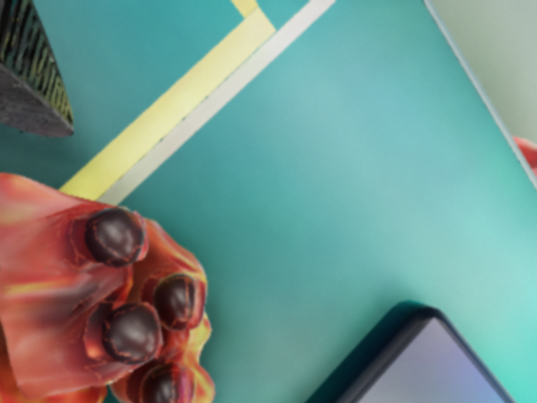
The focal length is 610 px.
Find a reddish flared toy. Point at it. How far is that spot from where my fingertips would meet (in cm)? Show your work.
Where the fingertips would meet: at (91, 298), depth ≈ 19.4 cm
Reddish flared toy: at (79, 330), depth ≈ 19.2 cm
Ahead = object depth - fingertip depth = 19.2 - 19.4 = -0.2 cm
Right of the fingertips ≈ -0.3 cm
Down from the fingertips ≈ 1.0 cm
Total distance = √(ahead² + right² + down²) = √((-0.2)² + (-0.3)² + 1.0²) = 1.1 cm
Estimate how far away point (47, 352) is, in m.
0.192
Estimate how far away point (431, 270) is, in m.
0.311
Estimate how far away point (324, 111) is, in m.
0.269
